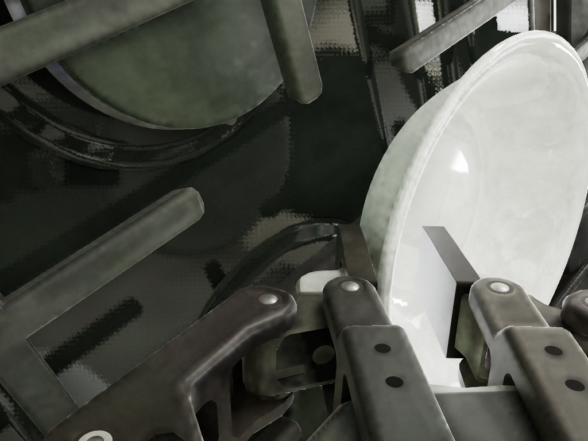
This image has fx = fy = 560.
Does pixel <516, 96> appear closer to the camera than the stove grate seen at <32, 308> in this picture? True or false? False
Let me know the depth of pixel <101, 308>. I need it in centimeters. 21.0
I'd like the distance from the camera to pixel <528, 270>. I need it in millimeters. 247
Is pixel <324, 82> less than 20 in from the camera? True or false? True
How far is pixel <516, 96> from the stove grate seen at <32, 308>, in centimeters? 18.0
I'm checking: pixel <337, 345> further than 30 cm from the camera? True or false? False
